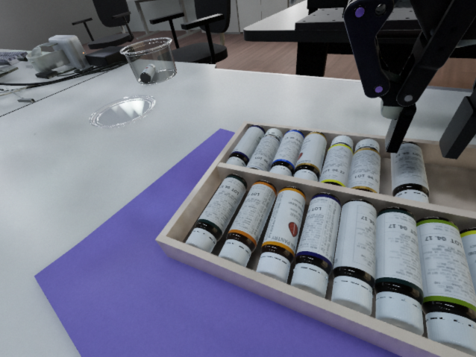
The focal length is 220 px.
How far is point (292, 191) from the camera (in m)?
0.18
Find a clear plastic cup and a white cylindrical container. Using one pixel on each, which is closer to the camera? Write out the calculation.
Clear plastic cup: at (151, 70), depth ≈ 49.2 cm
White cylindrical container: at (359, 233), depth ≈ 14.8 cm
Depths: 14.8 < 49.2
Answer: white cylindrical container
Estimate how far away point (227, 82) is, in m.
0.46
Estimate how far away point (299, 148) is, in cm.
23.3
